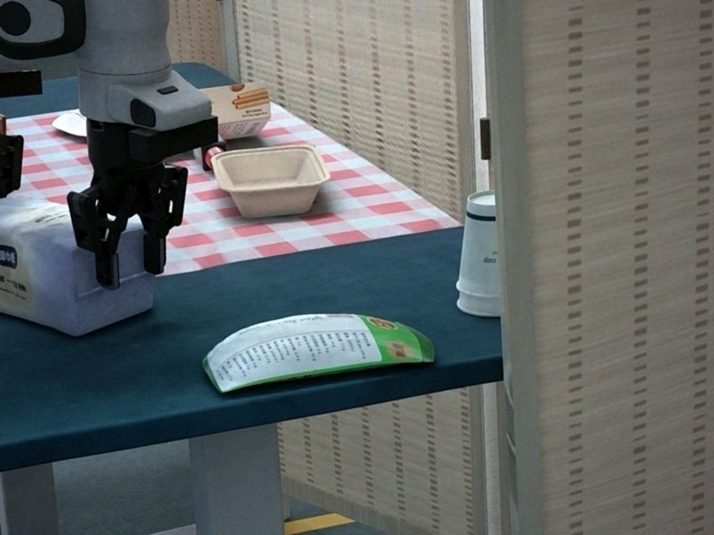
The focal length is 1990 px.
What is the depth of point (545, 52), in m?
1.651
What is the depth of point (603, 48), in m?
1.675
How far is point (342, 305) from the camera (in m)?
1.983
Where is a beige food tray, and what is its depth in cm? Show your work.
Position in the image: (240, 174)
Endpoints: (218, 186), (330, 176)
Size in the image = √((330 − 218)² + (186 − 176)²) = 112 px
True size ≈ 12.9 cm
Distance = focal length × true size ÷ size in the image = 1990 × 12.9 ÷ 112 = 229.2 cm
